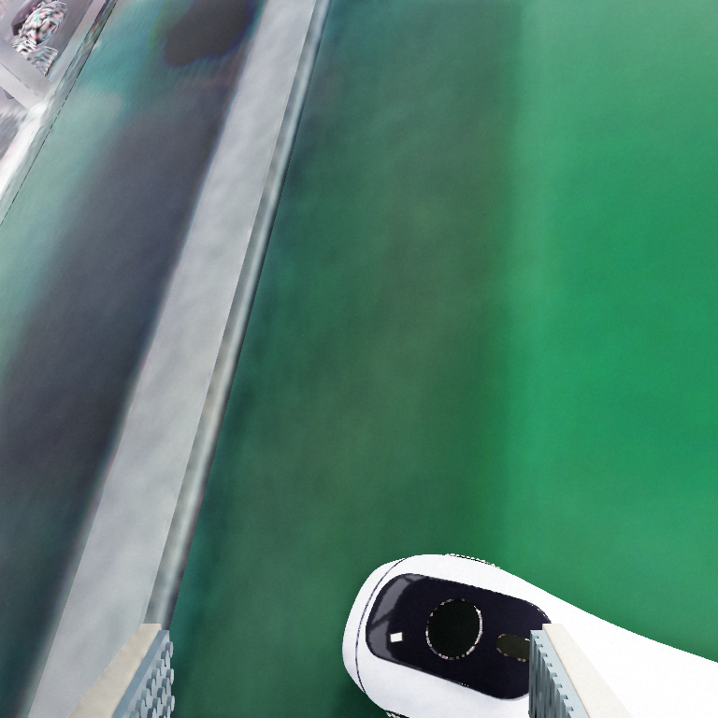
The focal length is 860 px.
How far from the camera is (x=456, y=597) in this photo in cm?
36.0

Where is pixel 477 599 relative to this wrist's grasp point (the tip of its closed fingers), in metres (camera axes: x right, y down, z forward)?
(0.050, 0.034, 0.157)

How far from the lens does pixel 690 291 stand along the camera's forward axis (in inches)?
18.03

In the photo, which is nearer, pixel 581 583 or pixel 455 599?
pixel 455 599

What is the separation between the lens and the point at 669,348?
0.445 m

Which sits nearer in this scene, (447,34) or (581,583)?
(581,583)

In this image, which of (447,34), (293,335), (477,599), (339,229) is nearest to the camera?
(477,599)

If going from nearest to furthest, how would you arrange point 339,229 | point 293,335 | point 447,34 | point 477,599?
point 477,599 → point 293,335 → point 339,229 → point 447,34

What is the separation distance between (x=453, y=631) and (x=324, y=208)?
1.386ft

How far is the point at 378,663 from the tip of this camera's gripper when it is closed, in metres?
0.187

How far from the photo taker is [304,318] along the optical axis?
0.627 meters

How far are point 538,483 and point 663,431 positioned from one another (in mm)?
67

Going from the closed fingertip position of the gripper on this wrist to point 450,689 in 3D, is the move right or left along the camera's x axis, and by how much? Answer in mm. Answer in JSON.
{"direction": "right", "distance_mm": 38}

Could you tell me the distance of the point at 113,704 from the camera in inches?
5.93

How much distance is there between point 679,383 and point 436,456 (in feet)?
0.449

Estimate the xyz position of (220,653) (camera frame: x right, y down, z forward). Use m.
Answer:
(-0.079, 0.168, 0.491)

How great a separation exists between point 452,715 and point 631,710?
73 millimetres

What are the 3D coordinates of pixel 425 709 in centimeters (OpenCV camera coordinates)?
(2.8, 14.4, 35.4)

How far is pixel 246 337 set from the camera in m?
0.653

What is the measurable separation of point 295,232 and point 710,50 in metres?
0.328

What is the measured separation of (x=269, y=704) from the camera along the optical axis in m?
0.453

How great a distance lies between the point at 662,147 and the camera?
53.0 cm

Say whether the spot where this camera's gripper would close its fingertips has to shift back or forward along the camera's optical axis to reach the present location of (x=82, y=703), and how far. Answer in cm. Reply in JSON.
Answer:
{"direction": "back", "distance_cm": 4.7}

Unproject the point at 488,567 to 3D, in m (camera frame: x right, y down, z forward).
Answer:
(0.057, 0.092, 0.378)

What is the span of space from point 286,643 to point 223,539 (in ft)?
0.311

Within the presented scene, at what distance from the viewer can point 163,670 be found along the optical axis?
174 mm

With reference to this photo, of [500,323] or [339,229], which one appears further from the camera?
[339,229]
